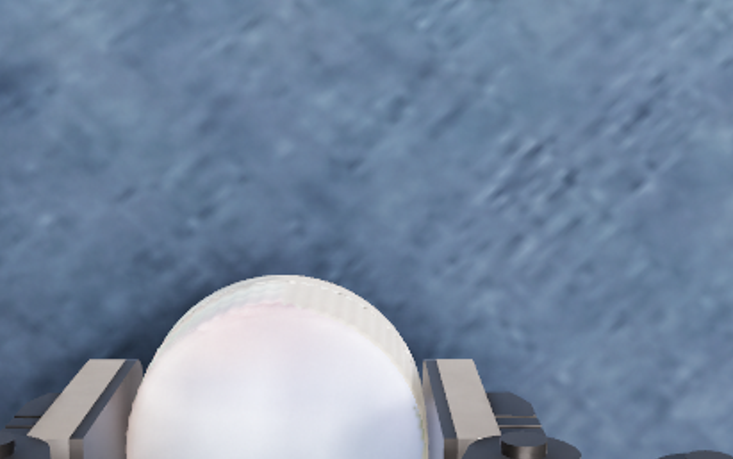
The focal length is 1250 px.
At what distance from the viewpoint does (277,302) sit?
16.2cm

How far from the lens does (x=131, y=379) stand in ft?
0.549

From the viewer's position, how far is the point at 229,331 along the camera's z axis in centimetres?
16.1

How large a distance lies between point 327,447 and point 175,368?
0.073 feet

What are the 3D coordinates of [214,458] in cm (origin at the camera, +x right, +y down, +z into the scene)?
(-2.0, 3.0, 16.3)

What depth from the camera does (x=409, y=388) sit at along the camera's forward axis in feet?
0.533

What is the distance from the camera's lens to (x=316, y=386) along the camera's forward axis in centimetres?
16.2

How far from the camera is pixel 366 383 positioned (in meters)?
0.162

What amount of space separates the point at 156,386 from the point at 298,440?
0.020 m

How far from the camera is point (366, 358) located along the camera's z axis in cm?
16.1

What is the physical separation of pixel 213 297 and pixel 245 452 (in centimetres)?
2.4

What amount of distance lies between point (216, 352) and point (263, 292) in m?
0.012

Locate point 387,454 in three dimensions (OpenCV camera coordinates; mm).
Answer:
(3, 29, 163)

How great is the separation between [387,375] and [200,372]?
0.024m

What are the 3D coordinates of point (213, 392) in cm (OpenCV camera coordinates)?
(-2.0, 2.1, 16.2)

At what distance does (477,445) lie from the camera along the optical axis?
0.440ft

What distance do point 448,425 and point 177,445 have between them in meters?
0.039

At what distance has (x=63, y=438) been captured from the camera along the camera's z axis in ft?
0.456
